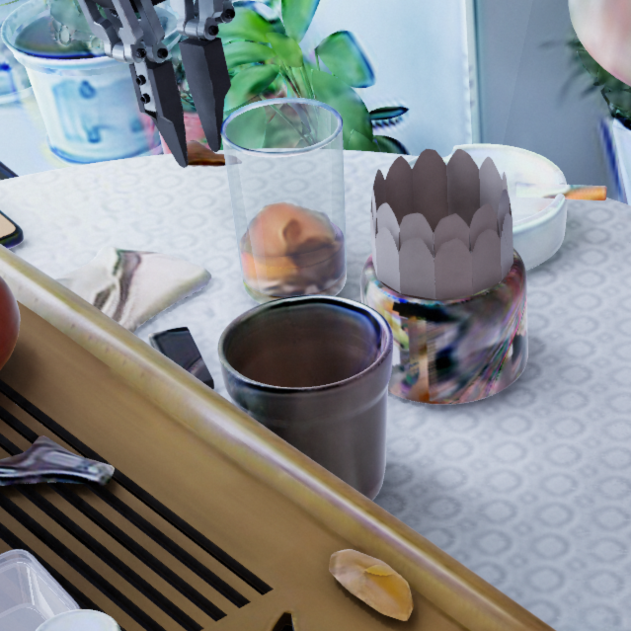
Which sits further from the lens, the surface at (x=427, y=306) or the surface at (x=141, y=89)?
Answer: The surface at (x=141, y=89)
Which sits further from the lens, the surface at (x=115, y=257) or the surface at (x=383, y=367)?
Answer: The surface at (x=115, y=257)
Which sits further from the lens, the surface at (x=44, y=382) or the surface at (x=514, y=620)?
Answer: The surface at (x=44, y=382)
